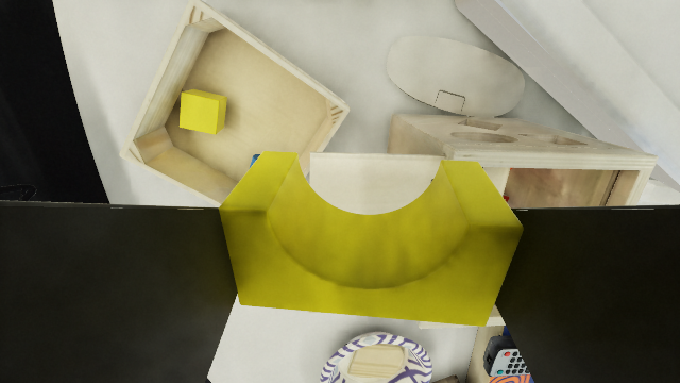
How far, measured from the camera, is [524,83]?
31.1 centimetres

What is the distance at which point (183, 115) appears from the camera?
0.258m

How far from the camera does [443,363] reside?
46.4 cm

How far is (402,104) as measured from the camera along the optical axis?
12.09 inches

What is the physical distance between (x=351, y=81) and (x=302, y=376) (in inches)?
15.93

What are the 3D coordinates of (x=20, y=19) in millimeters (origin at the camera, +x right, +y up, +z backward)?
(-887, 477, -852)

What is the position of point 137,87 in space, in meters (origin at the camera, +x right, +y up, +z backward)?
(-0.182, 0.093, -0.276)

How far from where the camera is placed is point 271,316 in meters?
0.394

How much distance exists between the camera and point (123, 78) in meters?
0.272

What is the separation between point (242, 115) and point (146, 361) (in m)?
0.275

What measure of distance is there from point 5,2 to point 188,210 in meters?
1.289

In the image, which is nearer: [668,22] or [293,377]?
[668,22]

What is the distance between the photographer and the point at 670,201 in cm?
35.6

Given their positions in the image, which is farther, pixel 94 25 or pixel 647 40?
pixel 94 25

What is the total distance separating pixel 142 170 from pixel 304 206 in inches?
11.48

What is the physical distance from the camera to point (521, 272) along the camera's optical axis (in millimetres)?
62

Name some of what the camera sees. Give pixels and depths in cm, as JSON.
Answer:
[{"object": "yellow block", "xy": [415, 256], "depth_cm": 7.2}]

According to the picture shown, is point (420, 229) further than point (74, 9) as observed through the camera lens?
No
